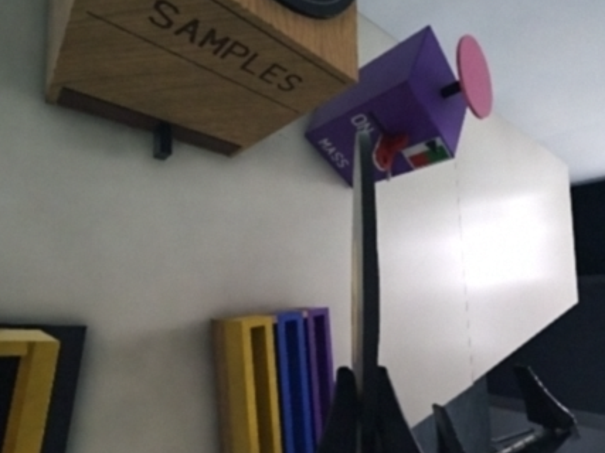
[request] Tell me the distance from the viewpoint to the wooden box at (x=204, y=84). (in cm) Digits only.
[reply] 27.2
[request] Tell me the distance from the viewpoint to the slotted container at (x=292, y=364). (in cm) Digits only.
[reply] 33.8
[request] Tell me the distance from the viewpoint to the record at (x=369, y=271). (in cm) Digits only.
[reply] 8.6
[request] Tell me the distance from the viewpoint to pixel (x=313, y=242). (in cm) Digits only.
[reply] 45.5
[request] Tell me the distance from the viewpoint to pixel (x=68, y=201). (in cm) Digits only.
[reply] 30.2
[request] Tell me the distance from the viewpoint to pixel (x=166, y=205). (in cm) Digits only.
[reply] 34.8
